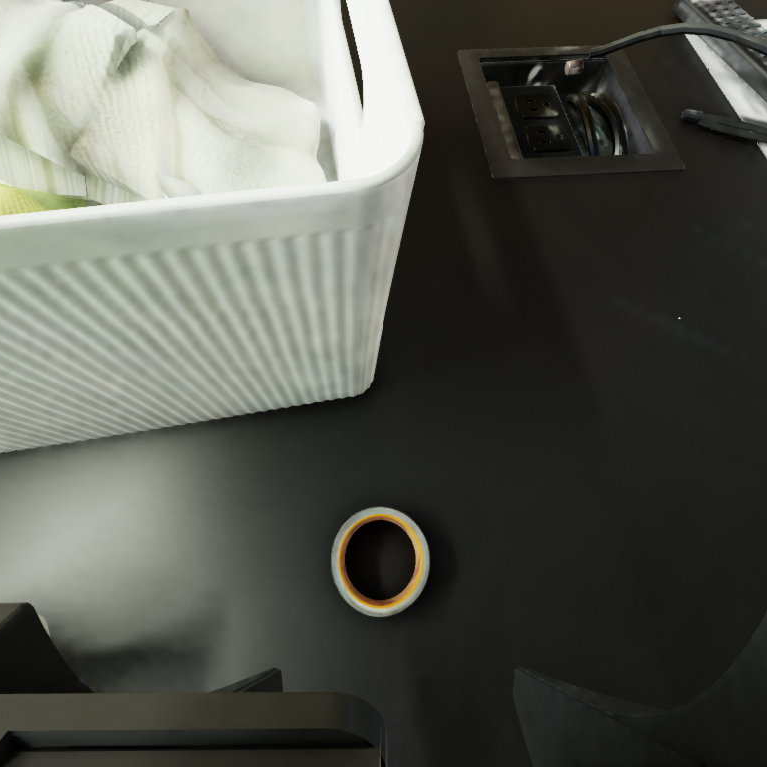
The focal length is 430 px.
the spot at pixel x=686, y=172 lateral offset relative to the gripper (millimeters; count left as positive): -232
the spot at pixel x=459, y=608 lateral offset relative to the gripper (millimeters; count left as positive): -31
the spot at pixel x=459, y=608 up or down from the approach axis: down
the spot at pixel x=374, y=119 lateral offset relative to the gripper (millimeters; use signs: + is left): +8
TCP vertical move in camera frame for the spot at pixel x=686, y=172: up
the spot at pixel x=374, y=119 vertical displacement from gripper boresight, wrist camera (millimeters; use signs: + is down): -180
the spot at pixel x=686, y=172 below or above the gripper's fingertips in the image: above
